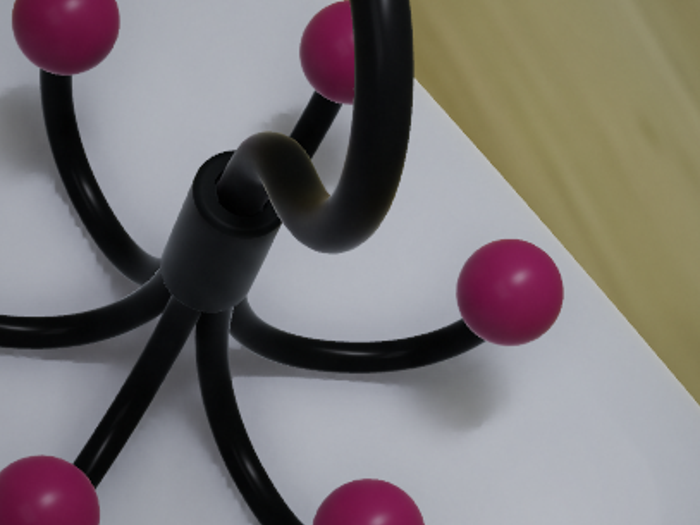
From the lens, the point at (93, 222) is about 485mm away.
Seen from the camera, the point at (583, 512) lies at a depth of 489mm.
The z-distance from the camera to the point at (36, 203) is 489mm.
Along the camera's viewing axis, the point at (406, 353) is 484mm out.
The point at (203, 284) sits 440mm from the camera.
